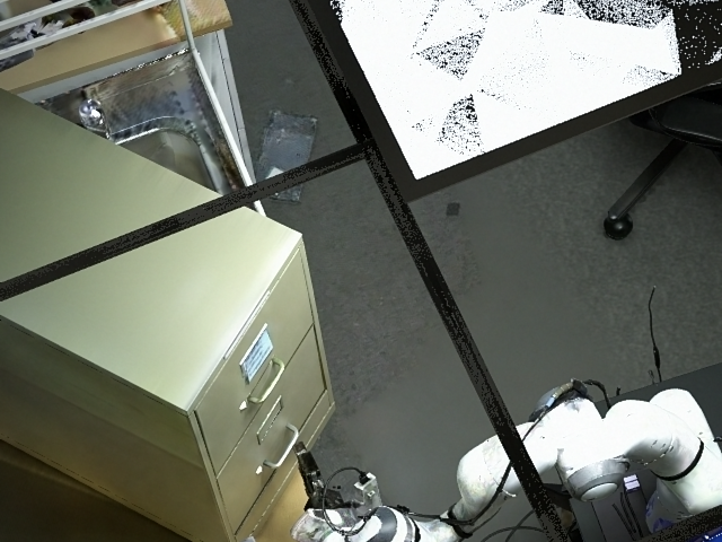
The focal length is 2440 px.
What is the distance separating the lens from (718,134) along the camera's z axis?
5.479 meters

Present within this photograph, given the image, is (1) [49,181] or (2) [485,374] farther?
(1) [49,181]

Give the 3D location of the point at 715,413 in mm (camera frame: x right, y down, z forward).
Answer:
(733, 295, 5049)

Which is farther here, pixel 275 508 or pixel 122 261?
pixel 275 508

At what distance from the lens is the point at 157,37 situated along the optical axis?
5.355 metres

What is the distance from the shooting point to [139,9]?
5061mm

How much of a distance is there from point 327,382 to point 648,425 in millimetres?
726

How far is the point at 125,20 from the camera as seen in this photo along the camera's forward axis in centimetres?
537.9

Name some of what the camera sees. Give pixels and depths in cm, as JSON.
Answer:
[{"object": "paper label", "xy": [261, 357], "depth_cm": 430.8}]

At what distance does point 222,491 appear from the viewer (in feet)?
14.721

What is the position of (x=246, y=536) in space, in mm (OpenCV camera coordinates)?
(-223, 518, 4759)

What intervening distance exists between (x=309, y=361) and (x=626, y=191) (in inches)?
63.89

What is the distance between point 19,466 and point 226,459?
0.676 m

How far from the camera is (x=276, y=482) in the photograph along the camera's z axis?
478.1 cm

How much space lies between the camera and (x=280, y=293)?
4268 millimetres

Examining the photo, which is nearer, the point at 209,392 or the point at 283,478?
the point at 209,392

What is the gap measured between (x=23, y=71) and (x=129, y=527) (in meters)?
1.100

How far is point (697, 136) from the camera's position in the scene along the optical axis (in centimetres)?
548.6
